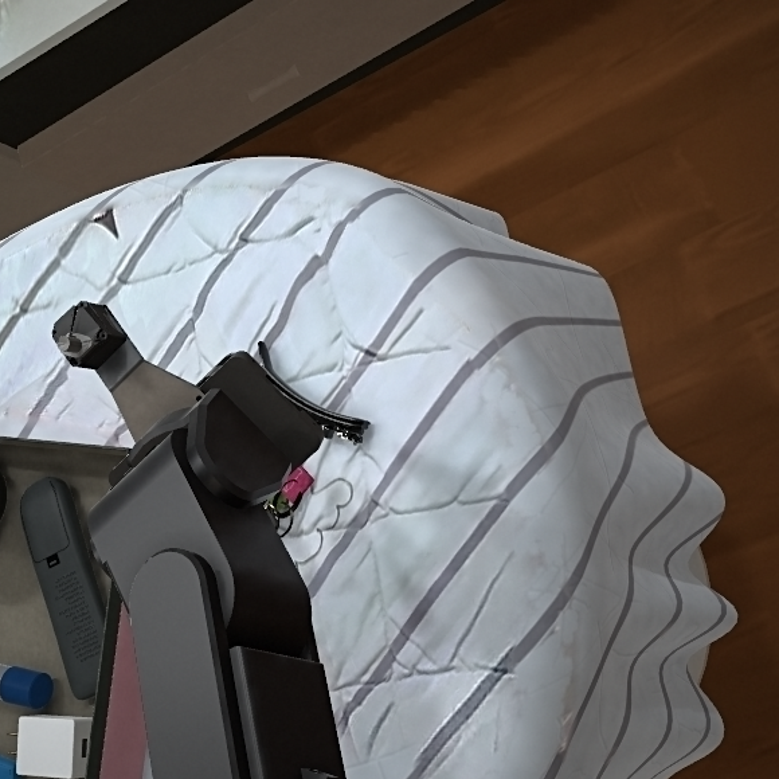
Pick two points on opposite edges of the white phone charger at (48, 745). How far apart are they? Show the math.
Physical size ≈ 4.0 cm
Endpoints: (46, 777), (50, 716)
Size in pixels = √((50 − 46)² + (777 − 716)²) = 61 px
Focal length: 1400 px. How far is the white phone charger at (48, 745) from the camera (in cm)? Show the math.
Distance from the camera = focal length × physical size ÷ size in pixels = 1400 × 4.0 ÷ 61 = 91.8 cm
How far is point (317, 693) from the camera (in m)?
0.605
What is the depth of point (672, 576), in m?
0.989
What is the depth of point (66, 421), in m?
0.996
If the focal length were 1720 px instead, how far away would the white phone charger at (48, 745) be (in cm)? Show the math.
Distance from the camera = focal length × physical size ÷ size in pixels = 1720 × 4.0 ÷ 61 = 112.8 cm
